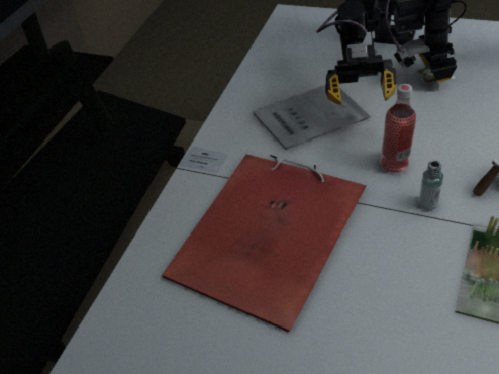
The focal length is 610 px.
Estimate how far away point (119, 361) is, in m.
1.140
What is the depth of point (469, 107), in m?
1.514
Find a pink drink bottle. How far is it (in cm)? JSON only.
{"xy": [405, 118], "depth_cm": 128.4}
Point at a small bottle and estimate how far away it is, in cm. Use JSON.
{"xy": [431, 201], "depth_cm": 127.5}
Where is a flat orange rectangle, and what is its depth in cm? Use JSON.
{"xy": [258, 216], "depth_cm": 133.1}
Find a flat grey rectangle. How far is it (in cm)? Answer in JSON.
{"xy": [290, 122], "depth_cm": 155.2}
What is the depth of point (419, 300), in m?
1.144
